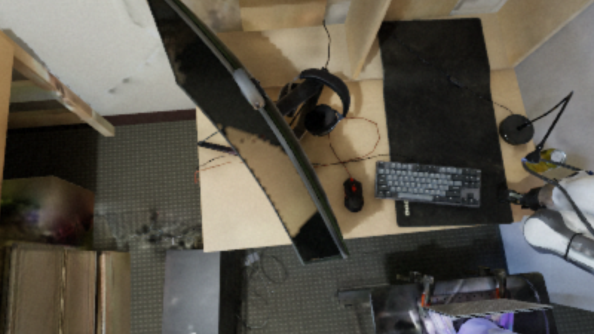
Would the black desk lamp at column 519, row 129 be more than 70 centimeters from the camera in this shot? Yes
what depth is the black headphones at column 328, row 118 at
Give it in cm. Depth: 103.3 centimeters.
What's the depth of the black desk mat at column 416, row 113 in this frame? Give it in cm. Roughly 125.7 centimeters from the viewpoint.
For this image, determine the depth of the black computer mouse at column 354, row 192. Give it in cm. Around 112.4 centimeters.
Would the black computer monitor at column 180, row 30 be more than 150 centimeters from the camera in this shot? No
